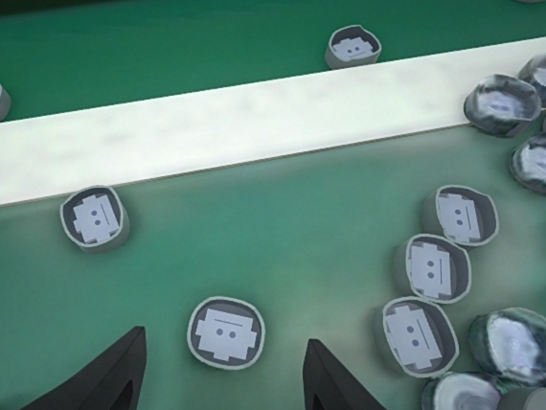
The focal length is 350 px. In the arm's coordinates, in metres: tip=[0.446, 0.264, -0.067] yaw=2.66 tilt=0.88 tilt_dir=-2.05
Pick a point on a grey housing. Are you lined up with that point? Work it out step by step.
Grey housing: pixel (443, 278)
Where the gripper would land if it went straight down: (224, 353)
Error right in the picture ≈ 0.087 m
Error up in the picture ≈ 0.035 m
Picture right, in the arm's axes = (cos(yaw), sin(yaw)) = (cos(2.66), sin(2.66)) = (-0.886, 0.463)
Picture up, in the arm's axes = (-sin(yaw), cos(yaw)) = (-0.463, -0.886)
Move = error right × picture right + error up × picture up = 0.087 × (-0.886, 0.463) + 0.035 × (-0.463, -0.886) = (-0.093, 0.009) m
New position = tip + move = (0.446, 0.264) + (-0.093, 0.009) = (0.353, 0.273) m
Length of the move = √((-0.093)² + 0.009²) = 0.093 m
Lined up (within 0.02 m)? 0.093 ≥ 0.02, so no
